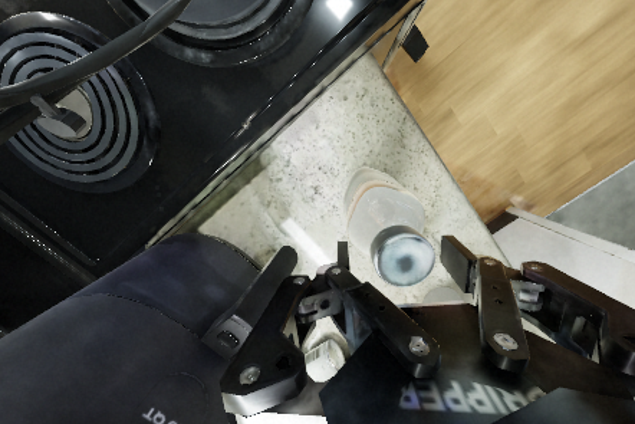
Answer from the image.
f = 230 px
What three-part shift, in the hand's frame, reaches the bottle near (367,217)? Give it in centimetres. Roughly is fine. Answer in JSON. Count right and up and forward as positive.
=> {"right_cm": -2, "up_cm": 2, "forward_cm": 2}
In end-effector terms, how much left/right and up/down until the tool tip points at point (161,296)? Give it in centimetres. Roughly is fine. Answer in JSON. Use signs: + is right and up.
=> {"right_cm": -21, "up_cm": -7}
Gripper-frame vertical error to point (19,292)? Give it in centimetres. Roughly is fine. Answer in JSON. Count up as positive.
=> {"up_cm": -9}
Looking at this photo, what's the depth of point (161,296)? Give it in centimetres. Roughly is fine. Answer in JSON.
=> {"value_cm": 23}
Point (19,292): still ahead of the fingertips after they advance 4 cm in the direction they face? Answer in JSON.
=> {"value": true}
